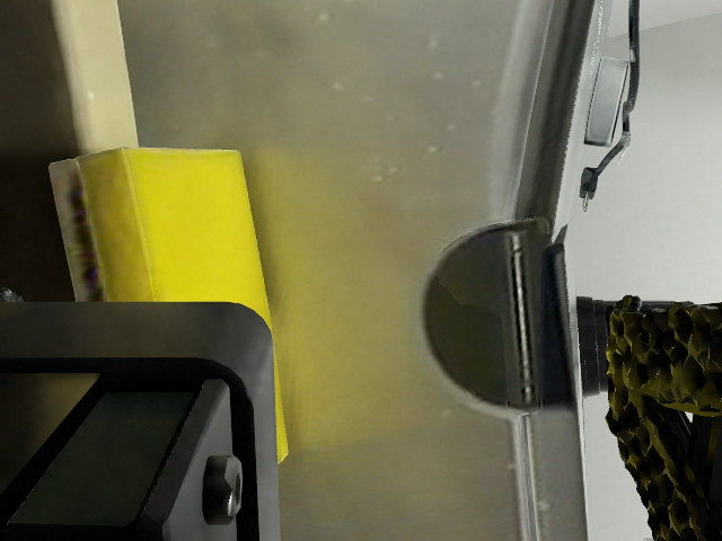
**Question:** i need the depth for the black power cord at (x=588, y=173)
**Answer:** approx. 80.5 cm

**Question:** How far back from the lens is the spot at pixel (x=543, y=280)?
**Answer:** approx. 25.9 cm

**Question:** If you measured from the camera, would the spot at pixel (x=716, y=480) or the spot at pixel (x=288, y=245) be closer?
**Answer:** the spot at pixel (x=716, y=480)

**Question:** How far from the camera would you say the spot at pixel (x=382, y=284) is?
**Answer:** approx. 27.0 cm

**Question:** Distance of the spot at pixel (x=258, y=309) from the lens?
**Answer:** approx. 26.8 cm

